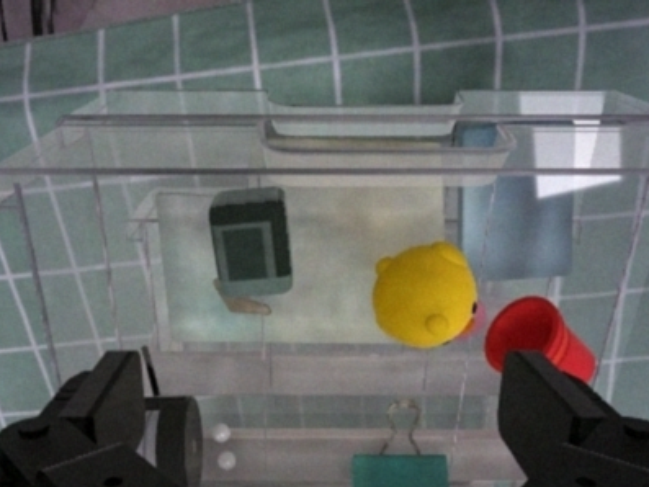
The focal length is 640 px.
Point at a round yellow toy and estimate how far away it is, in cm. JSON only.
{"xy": [443, 288], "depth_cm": 19.7}
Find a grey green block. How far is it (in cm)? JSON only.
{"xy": [268, 257], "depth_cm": 19.9}
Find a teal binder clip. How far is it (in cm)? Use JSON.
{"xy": [429, 469], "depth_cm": 25.7}
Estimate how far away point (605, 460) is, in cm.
8.9
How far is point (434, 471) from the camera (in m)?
0.26
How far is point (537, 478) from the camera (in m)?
0.09
